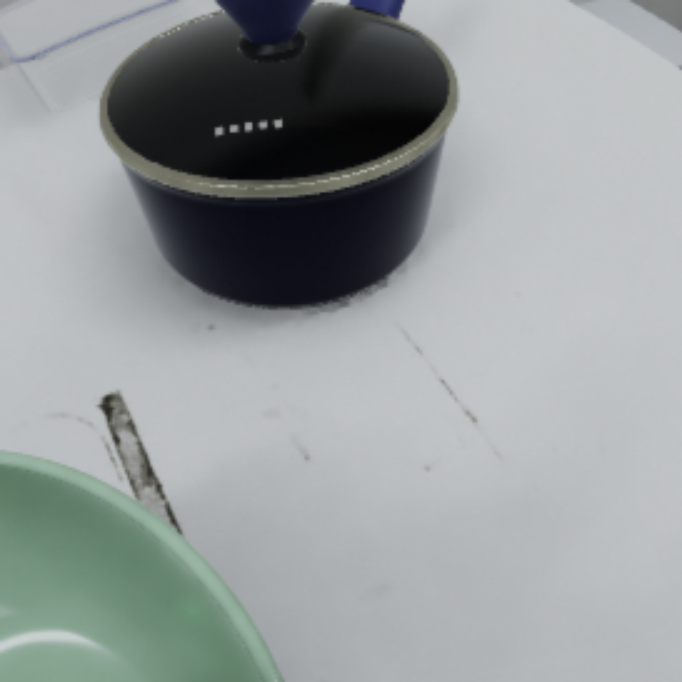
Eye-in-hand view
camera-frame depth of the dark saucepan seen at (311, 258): 25.0 cm
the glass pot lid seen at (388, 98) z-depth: 23.2 cm
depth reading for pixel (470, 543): 22.6 cm
